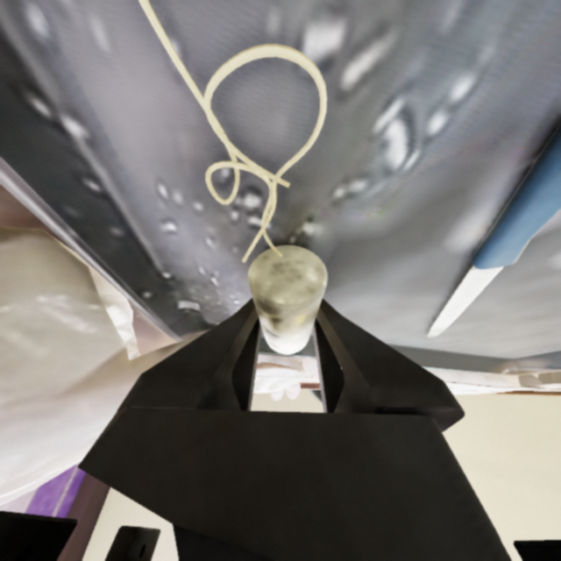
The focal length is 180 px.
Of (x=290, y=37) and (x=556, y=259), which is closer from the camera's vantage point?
(x=290, y=37)

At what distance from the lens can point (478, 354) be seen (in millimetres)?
227

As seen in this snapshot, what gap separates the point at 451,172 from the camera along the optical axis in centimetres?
5.9

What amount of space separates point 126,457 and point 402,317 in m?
0.172

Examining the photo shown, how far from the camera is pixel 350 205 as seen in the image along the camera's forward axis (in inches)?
2.75

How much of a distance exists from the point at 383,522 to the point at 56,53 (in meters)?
0.111

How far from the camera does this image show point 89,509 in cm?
106.6

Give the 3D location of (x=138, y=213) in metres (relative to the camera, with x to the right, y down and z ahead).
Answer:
(-0.058, -0.027, 0.075)

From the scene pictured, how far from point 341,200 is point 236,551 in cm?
8.6

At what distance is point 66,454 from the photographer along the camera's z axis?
7.9cm

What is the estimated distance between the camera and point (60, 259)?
0.085 metres

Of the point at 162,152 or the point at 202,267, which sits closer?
the point at 162,152

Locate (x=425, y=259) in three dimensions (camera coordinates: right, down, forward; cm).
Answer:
(7.4, -1.0, 9.3)

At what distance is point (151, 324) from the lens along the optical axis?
7.55 inches

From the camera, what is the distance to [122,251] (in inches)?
3.06

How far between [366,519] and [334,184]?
0.258 ft

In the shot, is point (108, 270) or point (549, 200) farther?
point (108, 270)

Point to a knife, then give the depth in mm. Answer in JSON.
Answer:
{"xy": [509, 245], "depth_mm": 71}
